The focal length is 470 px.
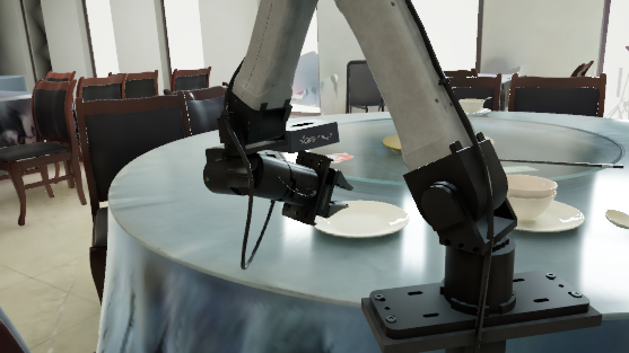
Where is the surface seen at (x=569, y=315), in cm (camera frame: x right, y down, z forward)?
(23.7, 12.9, 43.6)

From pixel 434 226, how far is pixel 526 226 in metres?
0.496

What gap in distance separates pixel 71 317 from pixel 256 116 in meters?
1.864

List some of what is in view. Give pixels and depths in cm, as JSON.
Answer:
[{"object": "white spoon", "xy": [618, 219], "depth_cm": 84.2}]

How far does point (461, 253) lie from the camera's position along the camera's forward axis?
0.422 metres

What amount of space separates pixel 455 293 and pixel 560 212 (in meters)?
0.546

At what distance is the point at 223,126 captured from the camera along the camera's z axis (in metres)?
0.593

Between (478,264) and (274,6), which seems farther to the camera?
(274,6)

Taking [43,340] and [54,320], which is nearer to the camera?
[43,340]

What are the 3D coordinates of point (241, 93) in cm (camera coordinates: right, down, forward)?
(-9.0, -10.2, 58.0)

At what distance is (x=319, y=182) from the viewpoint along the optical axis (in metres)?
0.676

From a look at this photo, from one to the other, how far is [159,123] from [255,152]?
5.163ft

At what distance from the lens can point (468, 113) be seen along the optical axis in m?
2.021

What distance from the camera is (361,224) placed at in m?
0.867

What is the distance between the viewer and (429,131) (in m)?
0.416

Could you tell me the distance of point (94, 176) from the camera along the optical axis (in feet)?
6.584

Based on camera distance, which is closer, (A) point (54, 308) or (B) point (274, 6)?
(B) point (274, 6)

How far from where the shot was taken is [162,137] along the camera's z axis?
6.775ft
